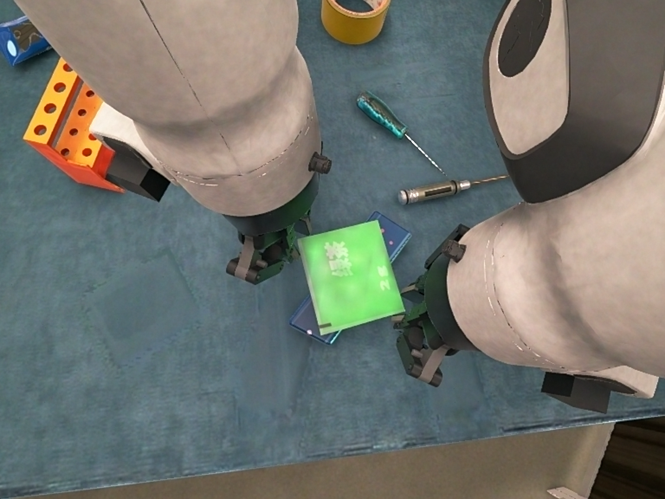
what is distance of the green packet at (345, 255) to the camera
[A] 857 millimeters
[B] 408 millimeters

[B] 408 millimeters

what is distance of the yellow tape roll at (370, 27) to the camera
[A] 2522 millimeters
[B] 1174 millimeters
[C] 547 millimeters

[C] 547 millimeters

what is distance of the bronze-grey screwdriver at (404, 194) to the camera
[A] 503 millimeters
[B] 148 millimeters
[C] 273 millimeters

[A] 503 millimeters

